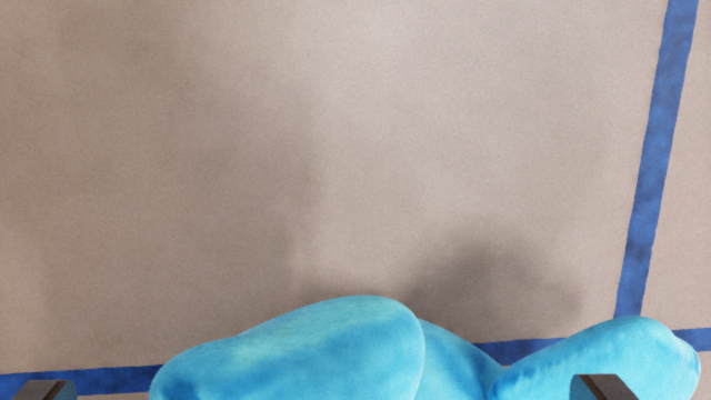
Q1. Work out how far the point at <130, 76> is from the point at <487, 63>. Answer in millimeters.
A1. 101 millimetres

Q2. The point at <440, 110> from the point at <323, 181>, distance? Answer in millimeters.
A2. 40 millimetres

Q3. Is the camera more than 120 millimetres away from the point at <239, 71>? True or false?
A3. true

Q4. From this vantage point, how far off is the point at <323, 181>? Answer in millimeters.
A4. 247 millimetres

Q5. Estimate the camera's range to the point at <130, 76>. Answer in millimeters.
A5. 226 millimetres

